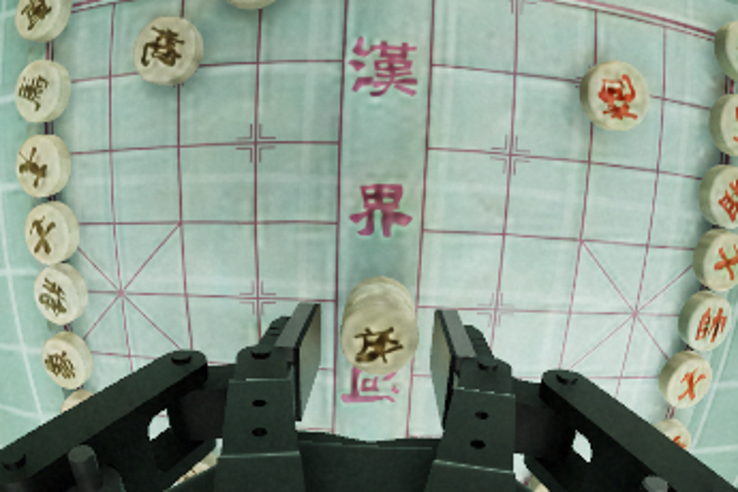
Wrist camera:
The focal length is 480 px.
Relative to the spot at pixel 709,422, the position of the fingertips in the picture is higher.
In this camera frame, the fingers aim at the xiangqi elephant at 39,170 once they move up.
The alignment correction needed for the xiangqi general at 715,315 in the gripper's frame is 14.0 cm right and 0.1 cm up.
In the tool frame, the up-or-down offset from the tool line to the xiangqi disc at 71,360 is 2.2 cm down.
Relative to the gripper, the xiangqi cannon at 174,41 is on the left.
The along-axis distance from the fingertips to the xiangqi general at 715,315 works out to 1.9 cm.
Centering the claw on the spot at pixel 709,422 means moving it 16.6 cm right and 6.2 cm down.
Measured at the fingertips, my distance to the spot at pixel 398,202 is 5.1 cm.
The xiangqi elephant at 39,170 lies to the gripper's left.
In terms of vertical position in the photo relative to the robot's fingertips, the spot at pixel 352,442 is further down.
